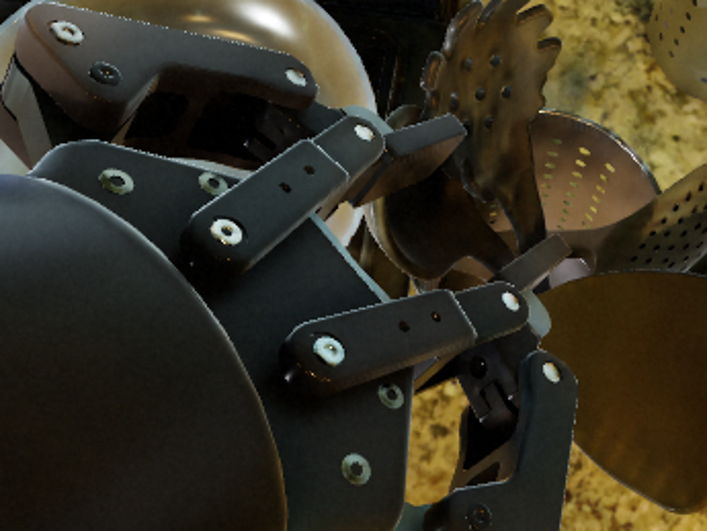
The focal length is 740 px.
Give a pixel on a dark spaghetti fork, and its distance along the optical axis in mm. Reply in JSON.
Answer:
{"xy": [462, 91], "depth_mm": 308}

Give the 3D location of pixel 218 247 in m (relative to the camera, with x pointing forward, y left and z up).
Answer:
(0.124, 0.020, 0.003)

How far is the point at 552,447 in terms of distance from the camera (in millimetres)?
141

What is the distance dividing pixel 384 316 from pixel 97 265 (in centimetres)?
5.8

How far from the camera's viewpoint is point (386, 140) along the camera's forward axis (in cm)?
18.1

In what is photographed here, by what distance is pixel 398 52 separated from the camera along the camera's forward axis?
55.5 cm

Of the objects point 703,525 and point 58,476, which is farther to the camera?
point 703,525

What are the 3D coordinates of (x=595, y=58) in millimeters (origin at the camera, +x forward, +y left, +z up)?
(533, -183, 157)

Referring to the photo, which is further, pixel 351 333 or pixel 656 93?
pixel 656 93

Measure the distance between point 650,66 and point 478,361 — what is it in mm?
440

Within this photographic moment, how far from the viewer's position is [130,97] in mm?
141

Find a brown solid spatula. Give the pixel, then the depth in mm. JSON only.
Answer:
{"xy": [650, 363], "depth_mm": 225}

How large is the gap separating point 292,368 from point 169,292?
35mm

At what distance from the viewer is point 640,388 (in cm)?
22.5

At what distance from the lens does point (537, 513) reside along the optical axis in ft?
0.422

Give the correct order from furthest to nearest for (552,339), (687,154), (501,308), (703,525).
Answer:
(687,154) > (703,525) > (552,339) > (501,308)

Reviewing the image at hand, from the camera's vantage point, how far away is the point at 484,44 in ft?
0.992

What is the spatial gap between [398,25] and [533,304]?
42.6 cm

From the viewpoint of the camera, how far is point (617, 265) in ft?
0.987
